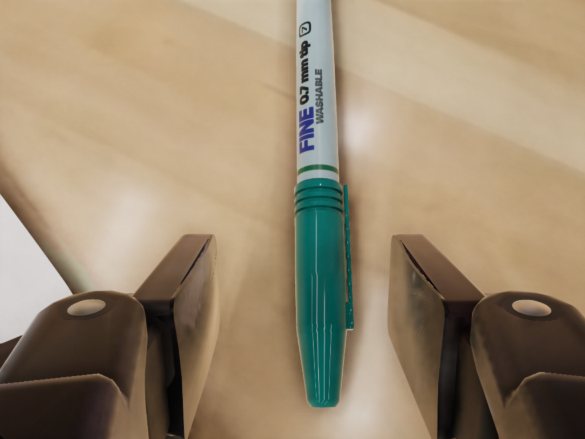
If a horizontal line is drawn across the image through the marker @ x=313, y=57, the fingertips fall below it.
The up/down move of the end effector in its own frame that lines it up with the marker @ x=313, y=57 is 5 centimeters up.
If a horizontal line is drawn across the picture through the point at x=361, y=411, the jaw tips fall above it.
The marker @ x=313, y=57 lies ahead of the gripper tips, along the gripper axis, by 4 centimeters.
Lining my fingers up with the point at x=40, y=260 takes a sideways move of 6 centimeters left.
